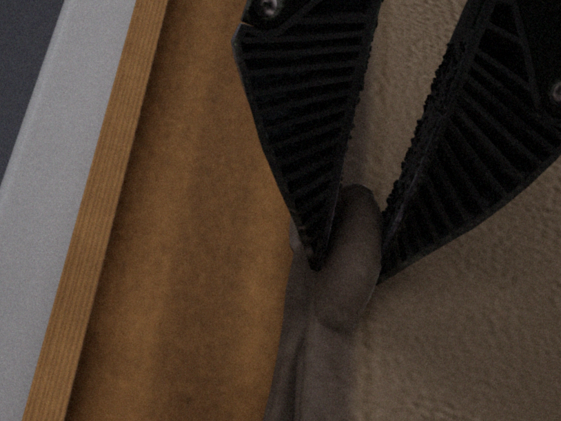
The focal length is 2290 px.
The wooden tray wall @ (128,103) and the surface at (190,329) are 0.07 m apart.
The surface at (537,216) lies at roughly 0.54 m from the camera.
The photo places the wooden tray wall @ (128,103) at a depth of 0.56 m.
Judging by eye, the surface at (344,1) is 0.49 m from the camera.
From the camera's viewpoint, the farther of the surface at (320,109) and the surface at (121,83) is the surface at (121,83).
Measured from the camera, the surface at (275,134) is 0.49 m away.
